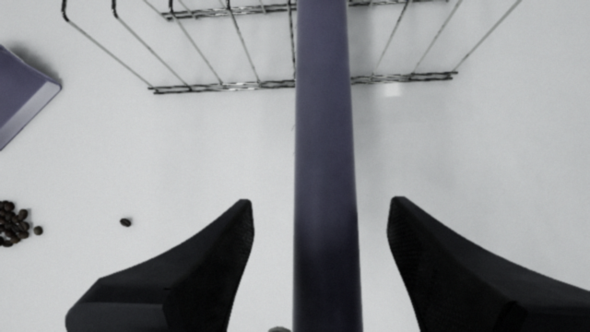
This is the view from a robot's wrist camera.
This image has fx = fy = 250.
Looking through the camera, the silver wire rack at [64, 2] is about 16.8 centimeters away.
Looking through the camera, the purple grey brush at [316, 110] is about 11.6 centimeters away.
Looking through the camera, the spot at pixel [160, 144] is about 26.6 centimeters away.
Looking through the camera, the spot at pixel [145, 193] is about 26.4 centimeters away.
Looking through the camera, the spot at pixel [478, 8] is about 25.2 centimeters away.
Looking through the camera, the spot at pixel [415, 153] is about 24.7 centimeters away.
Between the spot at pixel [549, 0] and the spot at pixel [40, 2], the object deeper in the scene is the spot at pixel [40, 2].
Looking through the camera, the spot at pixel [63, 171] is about 27.2 centimeters away.
